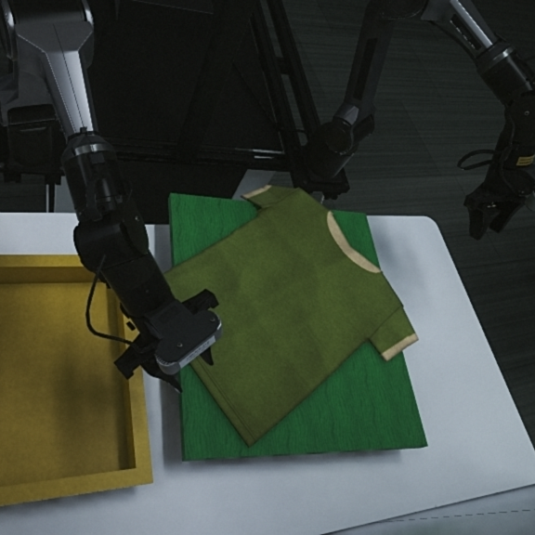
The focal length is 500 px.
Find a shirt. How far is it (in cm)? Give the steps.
Location: (288, 325)
Edge pixels: (231, 232), (324, 379)
Apparent span = √((324 − 231)² + (379 − 232)²) = 174 px
Physical span ≈ 30.4 cm
Depth = focal length × physical span ÷ apparent span = 500 × 30.4 ÷ 174 = 87.4 cm
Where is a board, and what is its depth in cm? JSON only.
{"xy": [322, 422], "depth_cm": 80.3}
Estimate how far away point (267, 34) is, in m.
1.35
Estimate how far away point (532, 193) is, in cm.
77.1
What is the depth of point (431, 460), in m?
0.91
